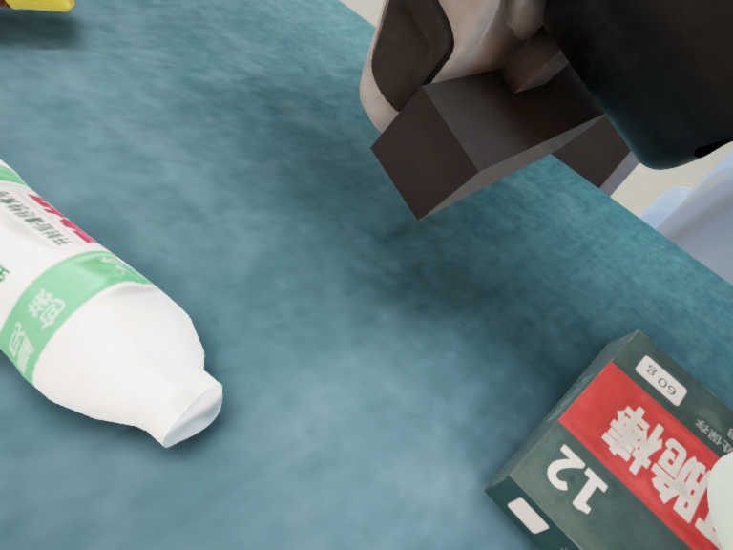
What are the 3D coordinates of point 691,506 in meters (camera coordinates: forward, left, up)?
(0.145, -0.105, -0.075)

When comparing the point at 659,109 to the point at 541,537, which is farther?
the point at 541,537

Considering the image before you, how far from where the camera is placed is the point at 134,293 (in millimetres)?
116

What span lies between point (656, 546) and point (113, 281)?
0.171 m

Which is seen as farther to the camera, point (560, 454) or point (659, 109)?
point (560, 454)

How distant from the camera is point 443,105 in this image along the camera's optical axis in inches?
4.29

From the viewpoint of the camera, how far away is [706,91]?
0.079 m

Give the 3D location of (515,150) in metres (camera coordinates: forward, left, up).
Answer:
(0.118, -0.039, 0.033)

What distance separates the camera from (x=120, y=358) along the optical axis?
0.107 metres

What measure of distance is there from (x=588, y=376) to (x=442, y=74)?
5.17 inches

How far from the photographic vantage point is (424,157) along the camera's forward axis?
0.115 metres

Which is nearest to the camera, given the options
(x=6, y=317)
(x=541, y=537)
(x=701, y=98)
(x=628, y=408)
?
(x=701, y=98)

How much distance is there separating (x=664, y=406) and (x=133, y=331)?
184 millimetres

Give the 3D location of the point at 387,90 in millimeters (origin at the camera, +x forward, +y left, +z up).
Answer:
(131, -6, 54)

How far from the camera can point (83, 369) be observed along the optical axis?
0.346 feet

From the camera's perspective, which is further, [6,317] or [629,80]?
[6,317]

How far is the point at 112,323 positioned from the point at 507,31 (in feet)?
0.411

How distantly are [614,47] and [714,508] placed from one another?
0.143 metres

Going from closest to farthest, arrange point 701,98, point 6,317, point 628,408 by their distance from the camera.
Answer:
1. point 701,98
2. point 6,317
3. point 628,408

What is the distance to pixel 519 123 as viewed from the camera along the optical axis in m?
0.124

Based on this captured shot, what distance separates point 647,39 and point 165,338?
12.3cm

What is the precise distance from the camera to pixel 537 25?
4.61 inches

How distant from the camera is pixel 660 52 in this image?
8.2cm
